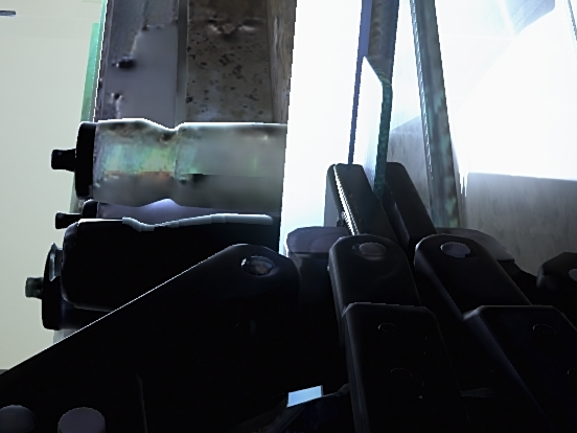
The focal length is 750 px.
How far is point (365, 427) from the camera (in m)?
0.080
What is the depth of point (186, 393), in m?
0.103
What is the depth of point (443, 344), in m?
0.094
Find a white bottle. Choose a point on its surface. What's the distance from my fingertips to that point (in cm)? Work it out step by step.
Where the fingertips would meet: pixel (363, 198), depth ~ 16.8 cm
White bottle: pixel (214, 168), depth ~ 67.0 cm
Forward = object depth - fingertip depth = 67.0 - 16.8 = 50.2 cm
Right of the fingertips ~ -3.4 cm
Down from the fingertips ~ 1.3 cm
Total distance = sqrt(forward**2 + right**2 + down**2) = sqrt(50.2**2 + (-3.4)**2 + 1.3**2) = 50.3 cm
